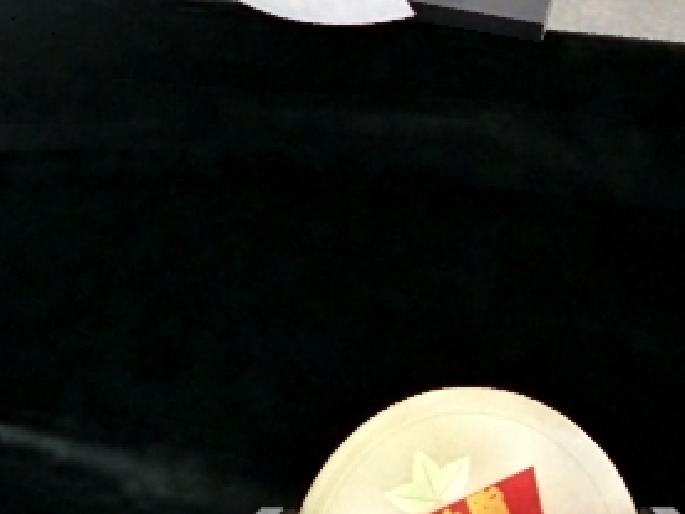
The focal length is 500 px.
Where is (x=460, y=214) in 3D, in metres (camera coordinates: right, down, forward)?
(0.038, -0.012, 0.153)

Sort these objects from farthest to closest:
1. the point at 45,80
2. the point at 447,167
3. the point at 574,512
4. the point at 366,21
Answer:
the point at 45,80
the point at 366,21
the point at 447,167
the point at 574,512

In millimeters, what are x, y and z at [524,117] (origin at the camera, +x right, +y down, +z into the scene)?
(62, -45, 162)

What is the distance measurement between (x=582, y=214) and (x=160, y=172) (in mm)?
134

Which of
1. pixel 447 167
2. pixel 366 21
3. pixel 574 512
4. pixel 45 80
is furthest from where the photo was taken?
pixel 45 80

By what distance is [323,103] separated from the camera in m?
0.19

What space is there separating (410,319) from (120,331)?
8.4cm

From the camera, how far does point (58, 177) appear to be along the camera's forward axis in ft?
0.65

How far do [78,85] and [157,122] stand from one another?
0.04m

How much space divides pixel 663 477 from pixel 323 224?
0.12 metres

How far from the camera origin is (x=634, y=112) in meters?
0.15

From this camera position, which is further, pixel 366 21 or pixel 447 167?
pixel 366 21

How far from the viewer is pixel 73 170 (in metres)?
0.20

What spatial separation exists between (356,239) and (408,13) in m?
0.09

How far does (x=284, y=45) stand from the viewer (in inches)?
7.95

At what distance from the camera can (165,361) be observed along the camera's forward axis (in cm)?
15.8

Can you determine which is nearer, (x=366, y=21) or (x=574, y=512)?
(x=574, y=512)

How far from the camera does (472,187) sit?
0.511ft

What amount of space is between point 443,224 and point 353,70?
0.222ft

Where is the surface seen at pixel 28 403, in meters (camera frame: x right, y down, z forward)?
(-0.081, 0.043, 0.163)

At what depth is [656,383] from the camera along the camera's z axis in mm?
113

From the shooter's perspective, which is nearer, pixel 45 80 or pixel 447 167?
pixel 447 167

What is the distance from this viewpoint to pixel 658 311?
0.12 m
